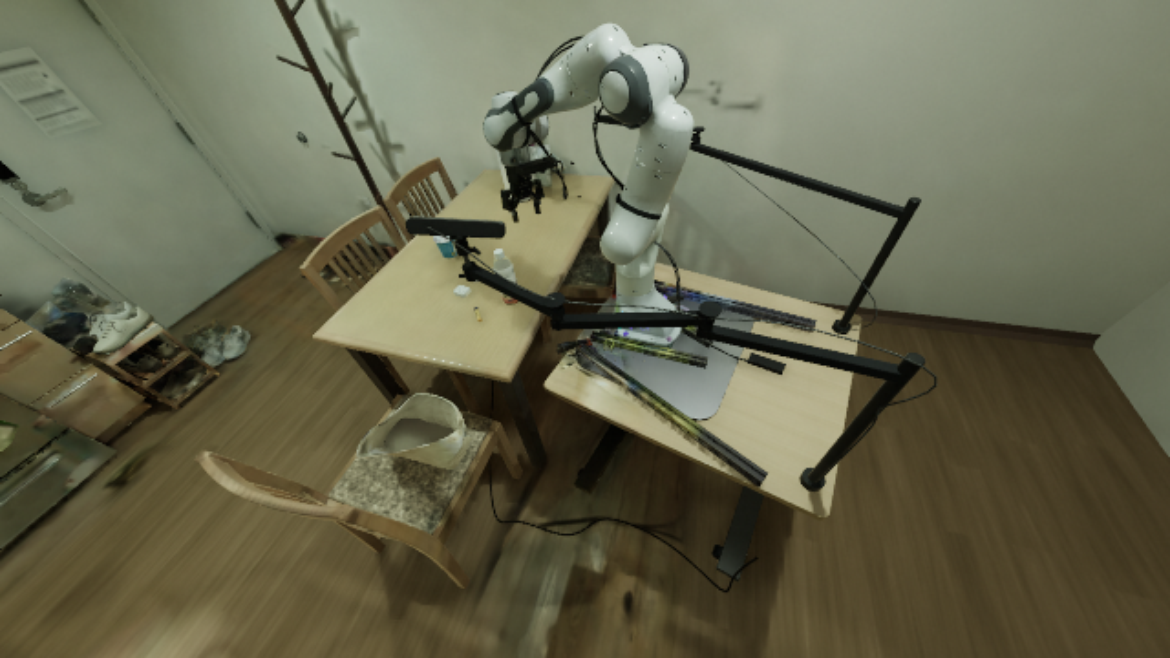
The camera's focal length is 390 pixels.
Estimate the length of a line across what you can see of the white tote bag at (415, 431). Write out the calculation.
True span ≈ 21.5 cm
Edge pixels: (412, 460), (420, 393)
Apparent span = √((420 − 412)² + (460 − 393)²) = 67 px
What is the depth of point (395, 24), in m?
1.77
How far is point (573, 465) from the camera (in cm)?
174.3
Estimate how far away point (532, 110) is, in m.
0.88
